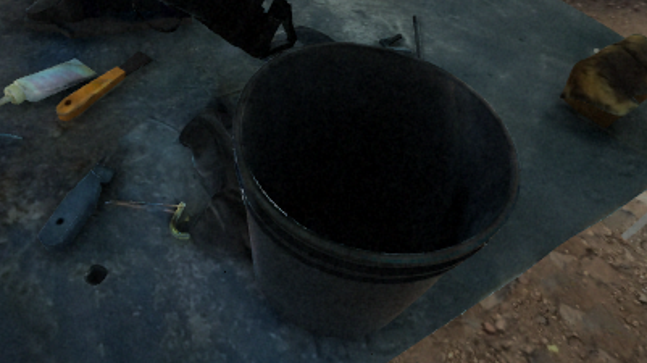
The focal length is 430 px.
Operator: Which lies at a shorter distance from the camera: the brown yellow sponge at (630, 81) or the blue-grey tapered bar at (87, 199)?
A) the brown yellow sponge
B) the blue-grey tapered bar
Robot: B) the blue-grey tapered bar
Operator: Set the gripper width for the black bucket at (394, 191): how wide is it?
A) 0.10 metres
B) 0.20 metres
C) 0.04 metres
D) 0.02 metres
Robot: B) 0.20 metres
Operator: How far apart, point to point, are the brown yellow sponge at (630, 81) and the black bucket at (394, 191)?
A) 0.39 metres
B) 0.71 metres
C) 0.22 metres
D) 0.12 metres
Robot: A) 0.39 metres
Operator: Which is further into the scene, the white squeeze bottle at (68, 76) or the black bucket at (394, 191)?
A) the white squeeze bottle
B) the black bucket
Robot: A) the white squeeze bottle
